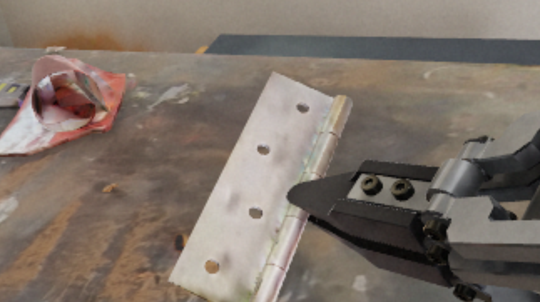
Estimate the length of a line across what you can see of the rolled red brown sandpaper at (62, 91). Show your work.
True size ≈ 8.0 cm
Opposite edges: (31, 107), (91, 77)
Size in pixels = √((91 - 31)² + (107 - 77)²) = 67 px
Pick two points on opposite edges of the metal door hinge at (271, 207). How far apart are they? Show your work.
True size ≈ 3.5 cm
Opposite edges: (217, 180), (305, 224)
Size in pixels = √((305 - 217)² + (224 - 180)²) = 98 px
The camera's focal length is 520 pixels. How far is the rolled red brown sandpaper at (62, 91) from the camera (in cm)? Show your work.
Depth = focal length × true size / size in pixels = 520 × 8.0 / 67 = 62.1 cm
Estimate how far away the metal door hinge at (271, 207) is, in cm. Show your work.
Depth = focal length × true size / size in pixels = 520 × 3.5 / 98 = 18.6 cm
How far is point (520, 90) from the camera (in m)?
0.575
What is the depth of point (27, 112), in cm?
65.5
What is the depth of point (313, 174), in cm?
18.8
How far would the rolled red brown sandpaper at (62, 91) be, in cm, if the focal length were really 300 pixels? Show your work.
Depth = focal length × true size / size in pixels = 300 × 8.0 / 67 = 35.8 cm
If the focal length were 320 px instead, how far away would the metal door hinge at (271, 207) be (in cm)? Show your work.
Depth = focal length × true size / size in pixels = 320 × 3.5 / 98 = 11.4 cm
